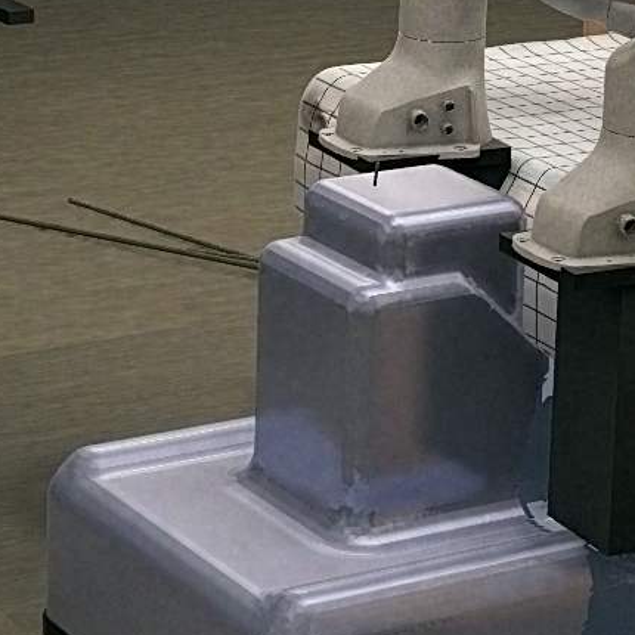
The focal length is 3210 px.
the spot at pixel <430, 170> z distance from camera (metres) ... 3.90
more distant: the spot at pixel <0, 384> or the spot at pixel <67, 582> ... spot at pixel <0, 384>
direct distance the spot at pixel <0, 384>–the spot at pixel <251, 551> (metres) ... 1.76
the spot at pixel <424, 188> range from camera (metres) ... 3.82
